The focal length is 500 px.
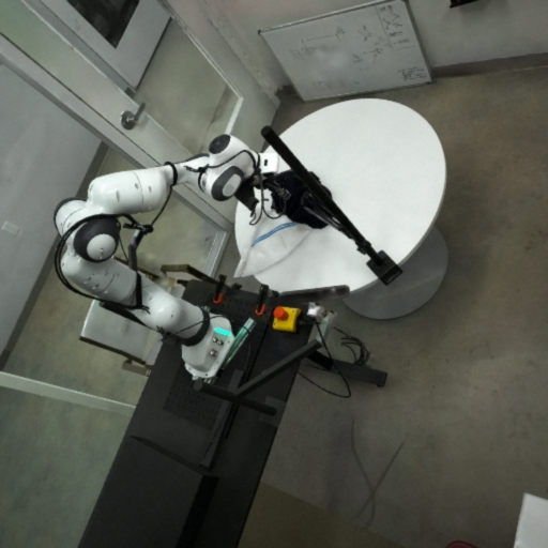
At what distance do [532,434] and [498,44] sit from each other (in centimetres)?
185.2

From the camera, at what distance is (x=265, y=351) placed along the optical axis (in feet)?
5.486

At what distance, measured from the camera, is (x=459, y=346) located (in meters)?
2.189

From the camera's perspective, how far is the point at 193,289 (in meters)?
1.958

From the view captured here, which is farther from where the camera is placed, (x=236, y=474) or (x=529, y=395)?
(x=529, y=395)

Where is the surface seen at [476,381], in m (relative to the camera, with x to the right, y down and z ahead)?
(0.851, 0.451, 2.097)

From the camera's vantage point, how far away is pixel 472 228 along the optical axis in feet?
7.793

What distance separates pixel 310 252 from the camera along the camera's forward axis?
75.39 inches

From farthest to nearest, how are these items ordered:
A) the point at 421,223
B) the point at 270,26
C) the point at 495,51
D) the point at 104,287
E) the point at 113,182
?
1. the point at 270,26
2. the point at 495,51
3. the point at 421,223
4. the point at 104,287
5. the point at 113,182

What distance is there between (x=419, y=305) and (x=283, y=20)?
175.8cm

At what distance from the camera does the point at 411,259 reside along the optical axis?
2459 millimetres

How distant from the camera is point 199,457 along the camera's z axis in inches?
64.62

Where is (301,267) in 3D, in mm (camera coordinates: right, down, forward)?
(104, -27, 1911)

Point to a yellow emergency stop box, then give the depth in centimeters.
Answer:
(291, 325), 159.3 centimeters

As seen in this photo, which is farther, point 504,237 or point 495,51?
point 495,51

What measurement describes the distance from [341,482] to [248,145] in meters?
2.086

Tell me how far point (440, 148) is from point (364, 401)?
117.4 cm

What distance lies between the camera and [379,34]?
2650mm
